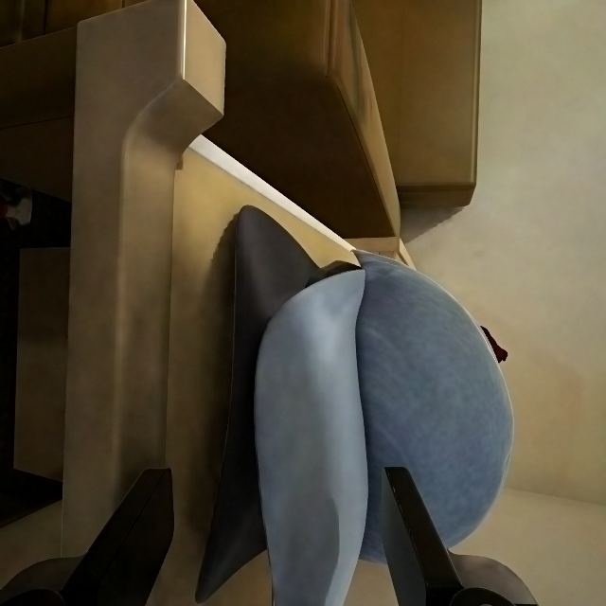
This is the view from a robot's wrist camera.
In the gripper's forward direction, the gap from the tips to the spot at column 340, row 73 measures 23.9 centimetres.
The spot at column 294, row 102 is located 33.7 centimetres from the end effector's fingertips.
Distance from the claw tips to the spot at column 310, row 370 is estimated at 3.5 centimetres.
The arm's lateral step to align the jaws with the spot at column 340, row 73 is 3.9 centimetres right.
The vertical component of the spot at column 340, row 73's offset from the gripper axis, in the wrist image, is 21.7 centimetres up.
